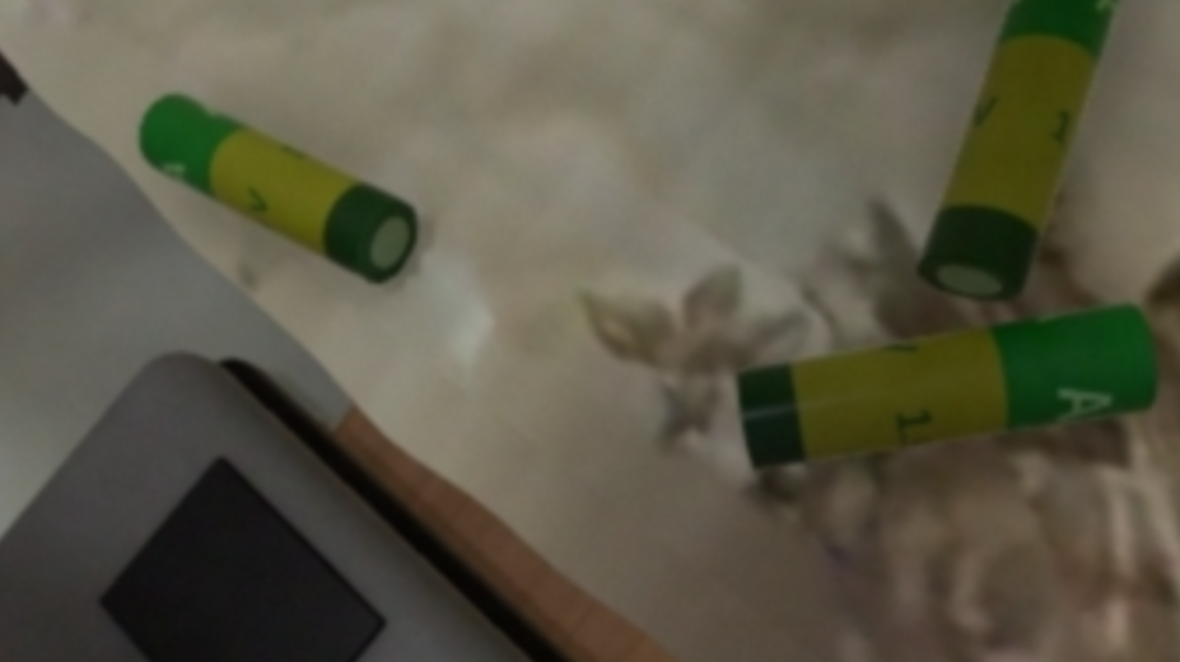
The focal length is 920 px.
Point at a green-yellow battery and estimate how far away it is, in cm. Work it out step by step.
Position in the image: (257, 173)
Endpoints: (144, 120), (409, 252)
Size in pixels = √((409 - 144)² + (252 - 120)²) = 296 px
Physical size ≈ 5.1 cm
Distance from the camera = focal length × physical size / size in pixels = 920 × 5.1 / 296 = 15.9 cm
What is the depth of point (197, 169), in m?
0.150
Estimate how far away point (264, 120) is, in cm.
16.4
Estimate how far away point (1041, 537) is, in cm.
11.9
